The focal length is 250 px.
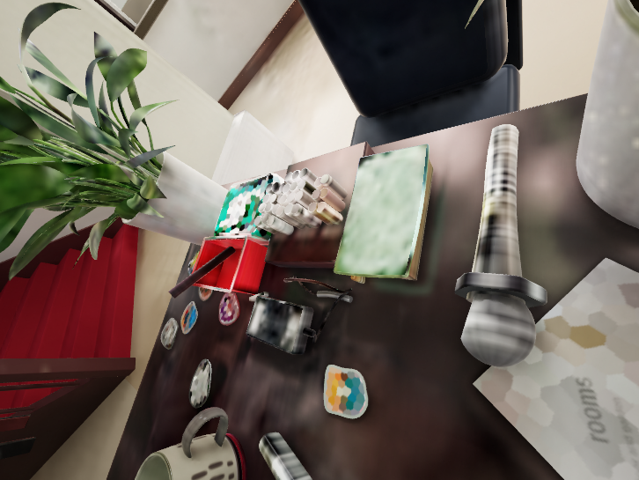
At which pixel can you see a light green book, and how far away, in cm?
(371, 232), 28.8 cm

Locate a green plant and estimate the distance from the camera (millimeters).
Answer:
(168, 201), 482 millimeters

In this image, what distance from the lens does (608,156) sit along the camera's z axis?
6.35 inches

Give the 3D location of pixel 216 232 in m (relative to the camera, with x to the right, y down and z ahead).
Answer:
(-0.194, -0.013, 0.486)

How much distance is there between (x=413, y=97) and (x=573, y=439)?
69.5cm

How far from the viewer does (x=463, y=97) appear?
1.998 feet

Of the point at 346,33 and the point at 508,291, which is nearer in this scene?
the point at 508,291

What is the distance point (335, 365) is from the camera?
0.305m

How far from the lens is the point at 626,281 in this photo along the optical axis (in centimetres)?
18.4

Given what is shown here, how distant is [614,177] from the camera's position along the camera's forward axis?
16.8 cm

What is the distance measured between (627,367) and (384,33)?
2.150ft

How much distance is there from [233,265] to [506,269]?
44.3 cm

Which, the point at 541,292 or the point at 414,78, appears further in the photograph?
the point at 414,78

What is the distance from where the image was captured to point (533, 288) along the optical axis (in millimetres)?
183

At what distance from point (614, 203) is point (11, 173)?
60.9 centimetres

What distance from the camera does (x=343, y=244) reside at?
1.004 feet

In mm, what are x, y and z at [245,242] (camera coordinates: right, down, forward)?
(-120, 4, 416)

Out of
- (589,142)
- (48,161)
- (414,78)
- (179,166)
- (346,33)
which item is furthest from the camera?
(414,78)

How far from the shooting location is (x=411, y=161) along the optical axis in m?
0.289
